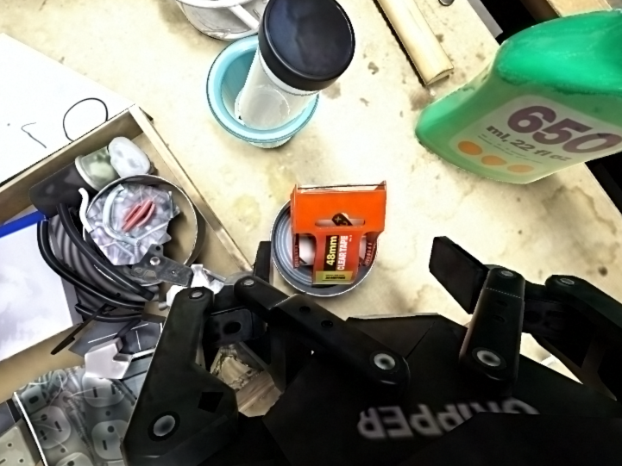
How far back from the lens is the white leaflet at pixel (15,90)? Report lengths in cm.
22.6 centimetres
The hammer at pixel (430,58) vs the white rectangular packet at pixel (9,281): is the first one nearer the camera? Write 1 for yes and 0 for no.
0
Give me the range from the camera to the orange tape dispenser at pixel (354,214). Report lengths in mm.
187 millimetres
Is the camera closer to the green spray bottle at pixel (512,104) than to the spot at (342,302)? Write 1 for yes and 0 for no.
1
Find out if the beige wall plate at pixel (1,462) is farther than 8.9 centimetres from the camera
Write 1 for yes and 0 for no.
1
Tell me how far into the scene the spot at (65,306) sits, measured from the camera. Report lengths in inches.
8.3 inches
